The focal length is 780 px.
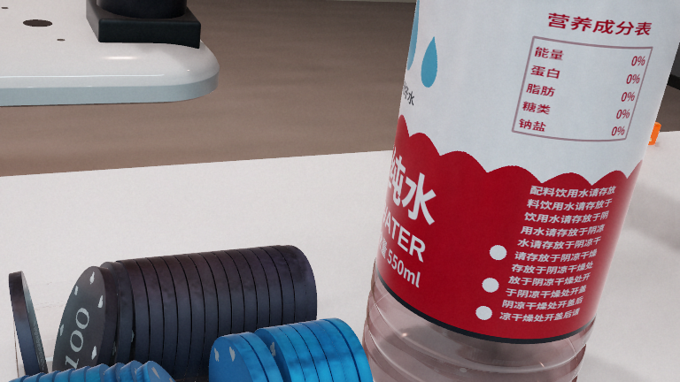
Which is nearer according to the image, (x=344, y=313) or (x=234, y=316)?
(x=234, y=316)

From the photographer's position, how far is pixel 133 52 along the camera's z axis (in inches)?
19.86

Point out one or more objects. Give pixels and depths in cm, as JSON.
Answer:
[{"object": "blue chip", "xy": [271, 365], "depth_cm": 16.8}, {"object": "black chip", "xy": [82, 331], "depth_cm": 19.6}]

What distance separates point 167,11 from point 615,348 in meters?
0.378

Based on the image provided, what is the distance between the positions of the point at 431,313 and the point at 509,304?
0.065 feet

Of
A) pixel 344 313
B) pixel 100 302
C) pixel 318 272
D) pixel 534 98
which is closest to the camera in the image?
pixel 534 98

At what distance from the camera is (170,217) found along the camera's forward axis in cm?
30.8

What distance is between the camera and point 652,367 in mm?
255

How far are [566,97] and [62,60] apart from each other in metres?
0.389

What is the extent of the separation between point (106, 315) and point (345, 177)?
7.55 inches

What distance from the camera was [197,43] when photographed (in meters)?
0.536

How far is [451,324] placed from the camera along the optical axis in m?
0.193

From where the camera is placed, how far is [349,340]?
178 mm

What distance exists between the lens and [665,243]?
0.340m

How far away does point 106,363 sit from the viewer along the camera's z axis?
0.183m

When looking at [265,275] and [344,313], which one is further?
[344,313]

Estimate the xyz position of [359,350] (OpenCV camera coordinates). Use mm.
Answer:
(4, 36, 177)

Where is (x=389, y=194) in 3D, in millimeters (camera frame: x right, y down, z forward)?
(13, 1, 205)
